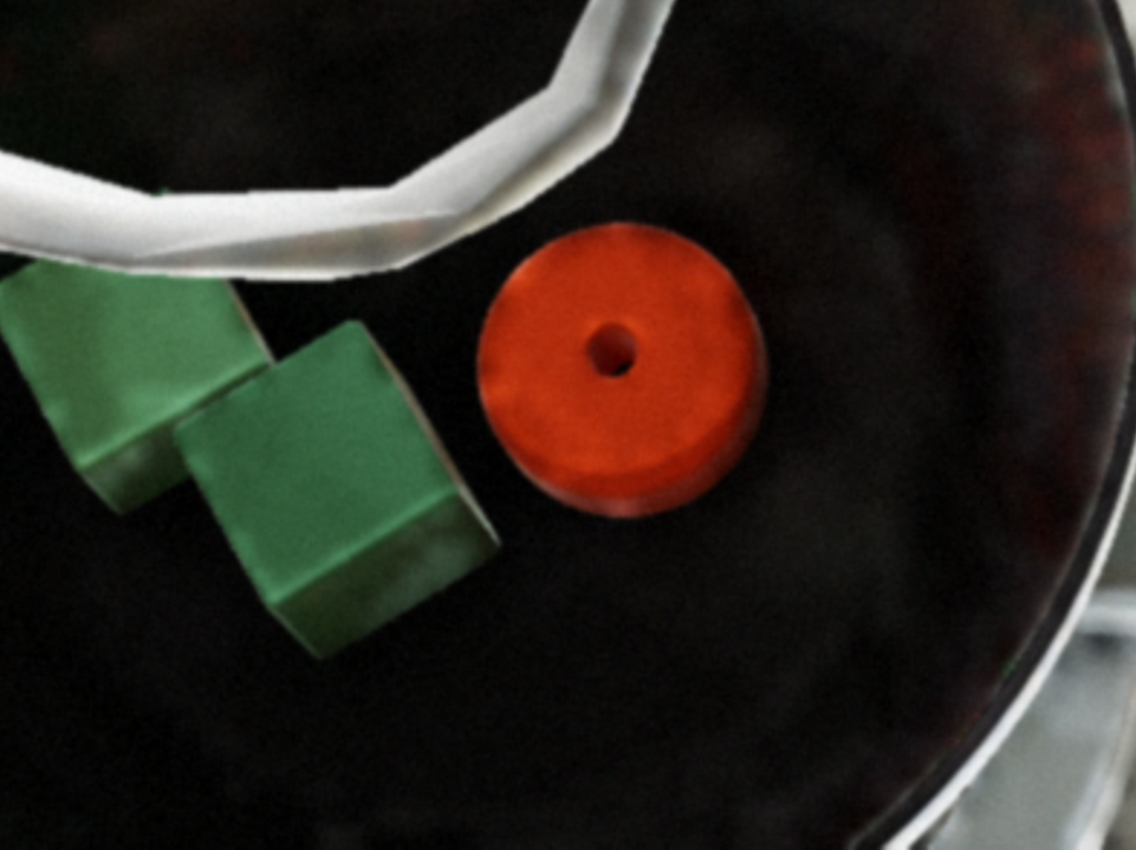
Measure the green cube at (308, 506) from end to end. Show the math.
Physical size ~ 2.7 cm
Edges: (234, 551), (435, 431)
Size in pixels = sqrt((435 - 234)**2 + (551 - 431)**2) = 234 px
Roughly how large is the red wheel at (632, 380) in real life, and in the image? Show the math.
Physical size ~ 3.4 cm
Edges: (520, 267), (726, 474)
Size in pixels = sqrt((726 - 520)**2 + (474 - 267)**2) = 292 px
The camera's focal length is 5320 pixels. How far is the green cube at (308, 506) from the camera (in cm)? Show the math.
Distance = focal length * physical size / size in pixels = 5320 * 2.7 / 234 = 61.4 cm
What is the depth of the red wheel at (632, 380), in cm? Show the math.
Distance = focal length * physical size / size in pixels = 5320 * 3.4 / 292 = 61.9 cm
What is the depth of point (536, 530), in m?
0.623
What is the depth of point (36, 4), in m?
0.644
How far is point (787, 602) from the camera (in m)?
0.612
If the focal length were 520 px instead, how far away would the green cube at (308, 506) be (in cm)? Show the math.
Distance = focal length * physical size / size in pixels = 520 * 2.7 / 234 = 6.0 cm
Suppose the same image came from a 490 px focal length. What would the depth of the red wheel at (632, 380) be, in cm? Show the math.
Distance = focal length * physical size / size in pixels = 490 * 3.4 / 292 = 5.7 cm
